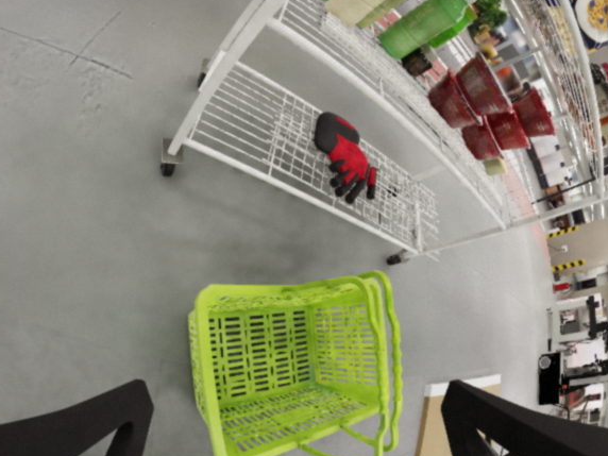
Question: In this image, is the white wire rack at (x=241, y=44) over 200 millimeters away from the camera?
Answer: yes

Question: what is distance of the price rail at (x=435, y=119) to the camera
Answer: approximately 441 millimeters

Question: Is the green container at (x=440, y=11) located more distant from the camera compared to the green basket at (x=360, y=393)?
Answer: no

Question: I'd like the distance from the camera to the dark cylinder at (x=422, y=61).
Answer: approximately 424 millimeters

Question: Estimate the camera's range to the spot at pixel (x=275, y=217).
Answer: approximately 671 millimeters

